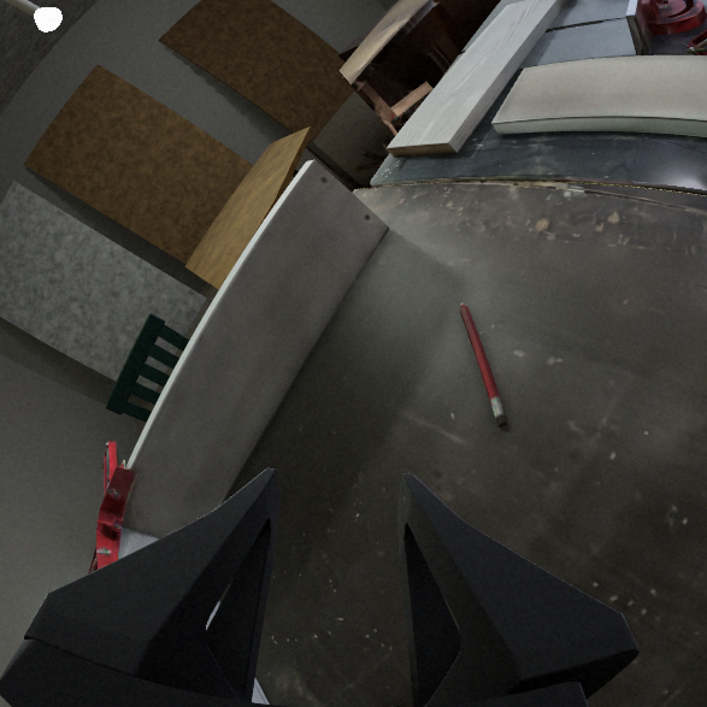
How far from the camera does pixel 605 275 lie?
24.2 cm

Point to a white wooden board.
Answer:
[341, 239]

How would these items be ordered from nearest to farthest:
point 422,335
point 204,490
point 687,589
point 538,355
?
1. point 687,589
2. point 538,355
3. point 422,335
4. point 204,490

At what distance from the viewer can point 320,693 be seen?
23.8cm

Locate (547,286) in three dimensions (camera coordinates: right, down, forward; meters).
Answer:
(0.148, -0.052, 0.274)

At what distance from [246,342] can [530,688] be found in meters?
0.399

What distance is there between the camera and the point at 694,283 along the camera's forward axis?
0.190 metres

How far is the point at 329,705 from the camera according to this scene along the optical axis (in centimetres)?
22.7

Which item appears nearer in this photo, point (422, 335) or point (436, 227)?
point (422, 335)

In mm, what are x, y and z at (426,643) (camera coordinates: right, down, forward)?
(18, 68, 75)

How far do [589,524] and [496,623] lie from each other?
0.196m

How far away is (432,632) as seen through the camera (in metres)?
0.077

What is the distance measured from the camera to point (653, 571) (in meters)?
0.145

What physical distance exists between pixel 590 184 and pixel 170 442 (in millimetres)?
483

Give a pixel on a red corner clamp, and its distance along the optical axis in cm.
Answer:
(112, 518), 36.0 cm

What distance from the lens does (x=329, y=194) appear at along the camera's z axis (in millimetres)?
401

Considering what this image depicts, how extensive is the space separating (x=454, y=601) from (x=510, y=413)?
8.60 inches

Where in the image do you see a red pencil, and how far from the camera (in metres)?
(492,389), 0.266 metres

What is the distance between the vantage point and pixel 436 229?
0.394 m

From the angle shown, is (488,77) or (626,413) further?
(488,77)
